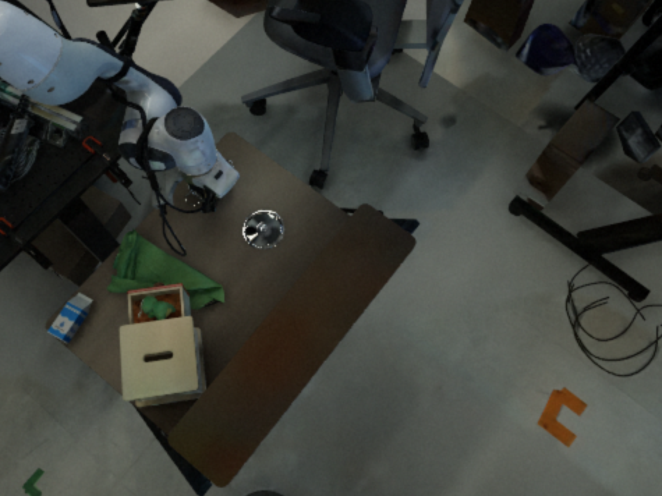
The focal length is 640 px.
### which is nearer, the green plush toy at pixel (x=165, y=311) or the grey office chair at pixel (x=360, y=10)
green plush toy

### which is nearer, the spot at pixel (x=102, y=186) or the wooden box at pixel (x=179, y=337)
wooden box at pixel (x=179, y=337)

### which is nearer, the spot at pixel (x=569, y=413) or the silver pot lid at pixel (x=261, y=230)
silver pot lid at pixel (x=261, y=230)

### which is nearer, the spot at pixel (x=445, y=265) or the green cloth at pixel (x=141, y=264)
green cloth at pixel (x=141, y=264)

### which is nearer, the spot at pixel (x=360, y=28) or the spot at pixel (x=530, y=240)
spot at pixel (x=360, y=28)

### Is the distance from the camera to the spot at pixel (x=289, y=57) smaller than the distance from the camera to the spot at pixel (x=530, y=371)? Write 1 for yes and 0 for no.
0

